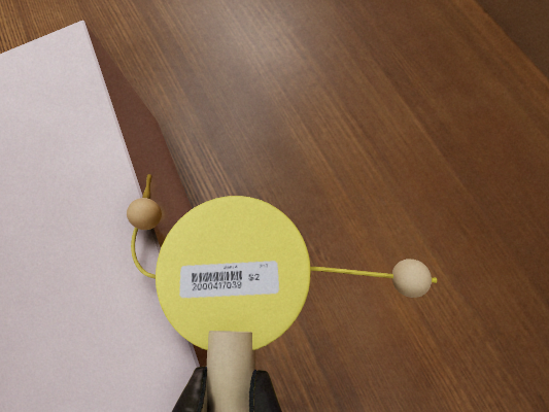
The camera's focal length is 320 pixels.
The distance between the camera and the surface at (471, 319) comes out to 19 cm.
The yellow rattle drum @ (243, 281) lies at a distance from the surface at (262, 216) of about 2 cm.
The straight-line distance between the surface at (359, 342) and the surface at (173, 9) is 29 cm.
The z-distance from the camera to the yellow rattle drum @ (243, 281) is 10 cm.
